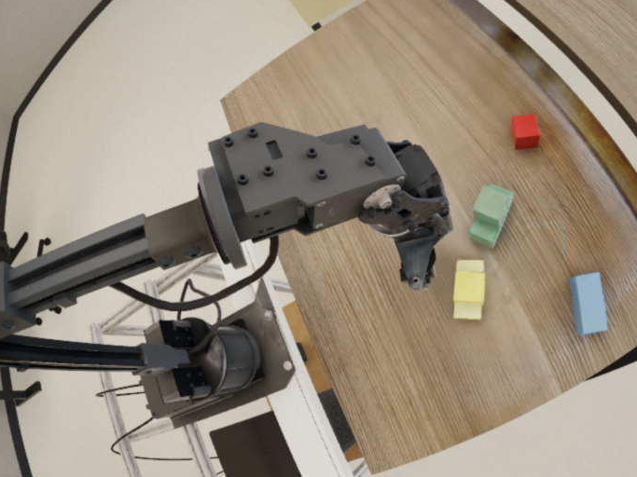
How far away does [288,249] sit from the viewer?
0.479 meters

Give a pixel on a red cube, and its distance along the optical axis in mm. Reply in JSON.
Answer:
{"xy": [522, 140], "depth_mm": 357}

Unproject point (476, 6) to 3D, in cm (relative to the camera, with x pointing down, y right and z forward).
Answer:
(-34.6, 23.2, 43.4)

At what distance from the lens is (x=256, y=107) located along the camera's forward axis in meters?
0.564

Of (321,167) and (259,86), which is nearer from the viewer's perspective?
(321,167)

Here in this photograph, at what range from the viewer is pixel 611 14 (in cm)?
23.7

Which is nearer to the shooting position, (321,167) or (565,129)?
(321,167)

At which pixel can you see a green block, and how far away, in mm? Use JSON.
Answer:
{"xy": [497, 201], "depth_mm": 325}

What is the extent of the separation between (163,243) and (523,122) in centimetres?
38.5

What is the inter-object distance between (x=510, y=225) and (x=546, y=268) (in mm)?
63

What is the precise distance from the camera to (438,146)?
1.386ft

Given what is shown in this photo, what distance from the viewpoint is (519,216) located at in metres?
0.364

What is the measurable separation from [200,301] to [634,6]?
1.611 ft

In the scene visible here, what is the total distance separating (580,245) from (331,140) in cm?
32.4

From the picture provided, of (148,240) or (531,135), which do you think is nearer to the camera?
(148,240)

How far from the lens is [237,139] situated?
0.547ft

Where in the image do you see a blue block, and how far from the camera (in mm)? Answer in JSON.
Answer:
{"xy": [585, 288], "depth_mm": 294}

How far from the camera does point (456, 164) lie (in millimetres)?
408

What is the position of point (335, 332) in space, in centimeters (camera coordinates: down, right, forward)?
(11.2, 2.0, 42.7)

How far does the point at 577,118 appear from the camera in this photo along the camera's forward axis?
347mm

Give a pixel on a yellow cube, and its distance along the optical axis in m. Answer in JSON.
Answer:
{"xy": [466, 280], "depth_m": 0.322}
